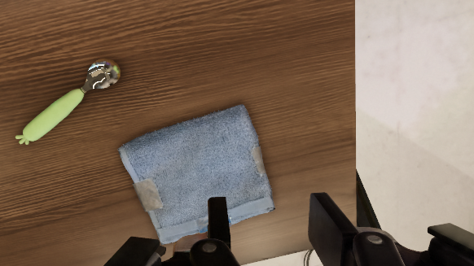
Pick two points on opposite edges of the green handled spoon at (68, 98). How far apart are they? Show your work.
True span ~ 14.9 cm
Endpoints: (15, 137), (117, 63)
Span in the image = sqrt((117 - 15)**2 + (137 - 63)**2) = 126 px
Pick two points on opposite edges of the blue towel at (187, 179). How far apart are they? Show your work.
True span ~ 17.1 cm
Endpoints: (137, 196), (262, 155)
Span in the image = sqrt((262 - 137)**2 + (196 - 155)**2) = 132 px
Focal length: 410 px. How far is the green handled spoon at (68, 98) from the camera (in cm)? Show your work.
Depth = focal length * true span / span in the image = 410 * 14.9 / 126 = 48.5 cm
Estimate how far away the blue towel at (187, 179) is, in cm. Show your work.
Depth = focal length * true span / span in the image = 410 * 17.1 / 132 = 53.1 cm
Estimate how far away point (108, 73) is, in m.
0.46
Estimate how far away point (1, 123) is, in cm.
47.2
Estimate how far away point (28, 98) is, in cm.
46.3
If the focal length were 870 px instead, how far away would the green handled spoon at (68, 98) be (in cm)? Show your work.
Depth = focal length * true span / span in the image = 870 * 14.9 / 126 = 102.9 cm
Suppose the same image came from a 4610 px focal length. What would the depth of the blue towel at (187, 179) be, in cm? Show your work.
Depth = focal length * true span / span in the image = 4610 * 17.1 / 132 = 597.2 cm
